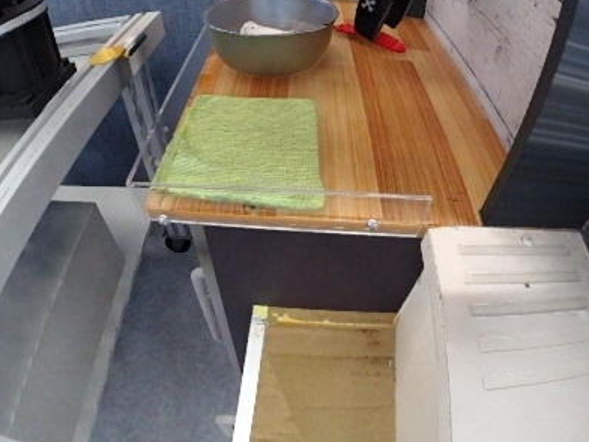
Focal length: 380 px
Query: How far is the metal bowl seen at x=286, y=11 from where the picture was taken, in centimetres?
Result: Approx. 34.2 cm
Query: Estimate how far from the lens the white cabinet seen at x=251, y=388 is. Measure in centimetres.
Result: Approx. 26.0 cm
Query: Quick one: depth of the surface at x=72, y=268, in centimetres?
Result: Approx. 43.4 cm
Query: Find the depth of the surface at x=328, y=151. Measure in centimetres.
Result: Approx. 24.6 cm
Query: Looking from the camera, how much further away is the surface at x=416, y=86 than the surface at x=583, y=349, in centimetres?
Result: Approx. 14.9 cm
Query: is the surface at x=343, y=325 closer than 38 cm to the camera
Return a boolean.
Result: True
Query: Let me know the depth of the surface at x=477, y=30. Measure in centimetres.
Result: Approx. 28.4 cm
Query: Depth to the surface at x=356, y=54, please. Measure in centimetres.
Result: Approx. 34.0 cm
